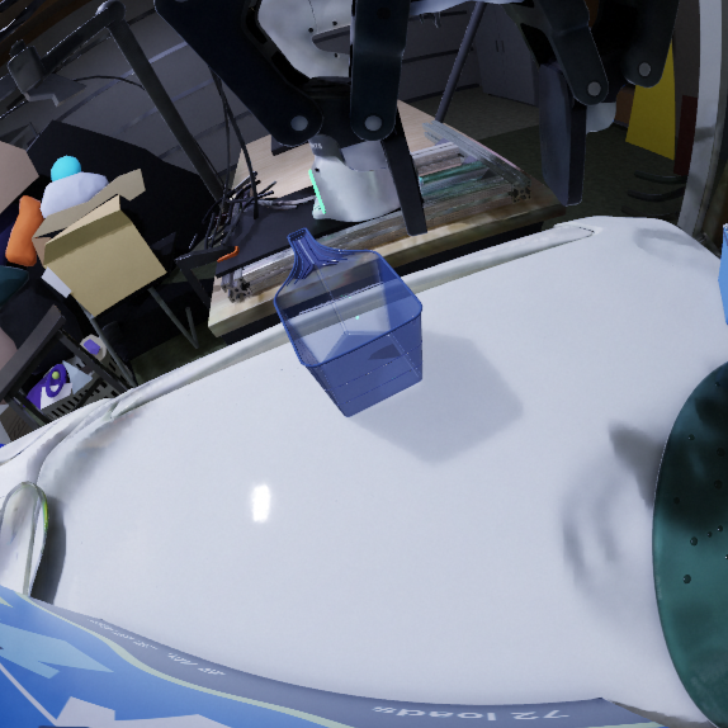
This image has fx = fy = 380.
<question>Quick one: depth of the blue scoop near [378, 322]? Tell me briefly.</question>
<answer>25.8 cm or so.</answer>
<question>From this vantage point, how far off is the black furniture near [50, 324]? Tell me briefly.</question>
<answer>About 113.6 cm from the camera.</answer>
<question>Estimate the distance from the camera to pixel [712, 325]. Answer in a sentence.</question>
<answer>The depth is 19.1 cm.</answer>
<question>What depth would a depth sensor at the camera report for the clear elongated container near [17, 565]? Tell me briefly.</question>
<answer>Roughly 19.1 cm from the viewpoint.</answer>
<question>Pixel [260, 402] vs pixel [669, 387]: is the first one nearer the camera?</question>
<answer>No</answer>
